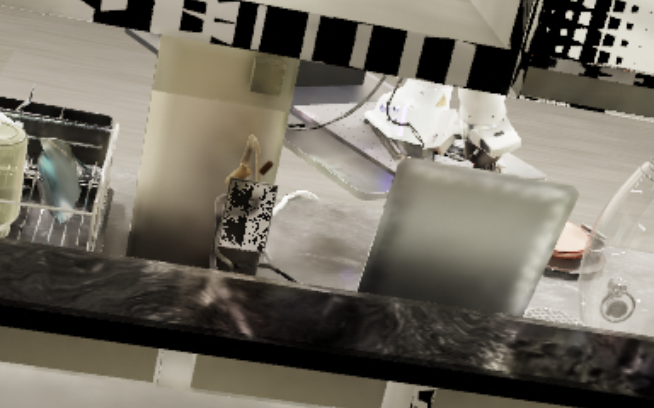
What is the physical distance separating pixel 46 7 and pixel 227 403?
1.121 m

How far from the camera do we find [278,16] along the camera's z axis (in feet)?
5.363

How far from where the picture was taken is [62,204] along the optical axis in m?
1.899

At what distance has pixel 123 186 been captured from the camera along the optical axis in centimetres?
226.9

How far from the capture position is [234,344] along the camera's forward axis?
1.835m

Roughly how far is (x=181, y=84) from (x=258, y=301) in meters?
0.357

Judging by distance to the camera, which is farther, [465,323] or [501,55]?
[465,323]

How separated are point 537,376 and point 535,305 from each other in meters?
0.265

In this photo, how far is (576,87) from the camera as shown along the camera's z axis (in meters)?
1.810

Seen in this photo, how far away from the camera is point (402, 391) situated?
6.480 feet

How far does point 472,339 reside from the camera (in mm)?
1888

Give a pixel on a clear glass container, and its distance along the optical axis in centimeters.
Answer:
[642, 255], 187.2 centimeters

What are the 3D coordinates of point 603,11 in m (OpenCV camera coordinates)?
(0.393, -0.274, 1.667)

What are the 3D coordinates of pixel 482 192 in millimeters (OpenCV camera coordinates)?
(235, -17, 1777)

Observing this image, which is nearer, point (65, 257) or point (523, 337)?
point (65, 257)

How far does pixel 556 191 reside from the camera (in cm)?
177.4

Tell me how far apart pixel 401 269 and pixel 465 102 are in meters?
0.445

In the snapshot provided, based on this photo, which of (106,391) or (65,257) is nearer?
(65,257)
